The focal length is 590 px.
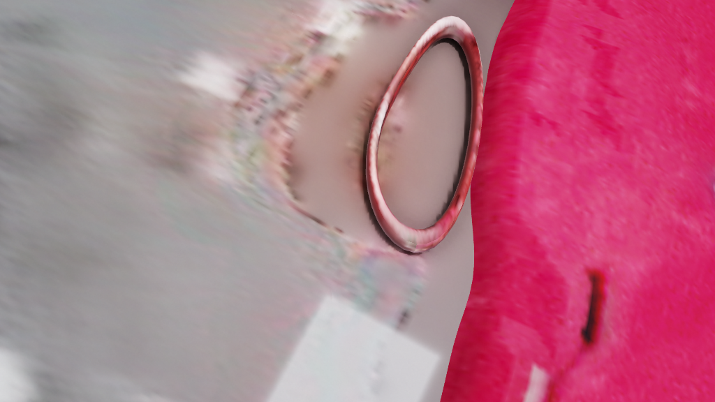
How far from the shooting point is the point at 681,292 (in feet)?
0.669

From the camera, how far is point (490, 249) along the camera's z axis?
207 millimetres

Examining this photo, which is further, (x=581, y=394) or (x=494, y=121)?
(x=494, y=121)

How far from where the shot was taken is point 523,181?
206 millimetres

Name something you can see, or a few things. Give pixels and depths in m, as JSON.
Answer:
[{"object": "red bangle", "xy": [432, 235], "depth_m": 0.199}]

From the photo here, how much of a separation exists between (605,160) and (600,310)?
5.3 cm

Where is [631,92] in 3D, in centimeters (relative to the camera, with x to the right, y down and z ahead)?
(10.1, -4.0, 21.7)

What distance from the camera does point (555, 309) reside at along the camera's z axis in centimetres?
19.1

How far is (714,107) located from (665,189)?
49 millimetres

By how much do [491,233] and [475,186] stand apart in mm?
20

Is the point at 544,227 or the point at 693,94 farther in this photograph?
the point at 693,94

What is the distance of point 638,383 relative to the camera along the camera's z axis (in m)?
0.196

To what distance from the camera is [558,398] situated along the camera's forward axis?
0.187 metres

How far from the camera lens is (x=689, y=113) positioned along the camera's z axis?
0.222 metres

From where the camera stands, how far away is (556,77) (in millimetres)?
221

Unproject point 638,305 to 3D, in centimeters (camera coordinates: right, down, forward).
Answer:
(9.5, 3.5, 20.0)

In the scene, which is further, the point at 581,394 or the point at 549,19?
the point at 549,19

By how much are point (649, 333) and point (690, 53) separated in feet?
0.374
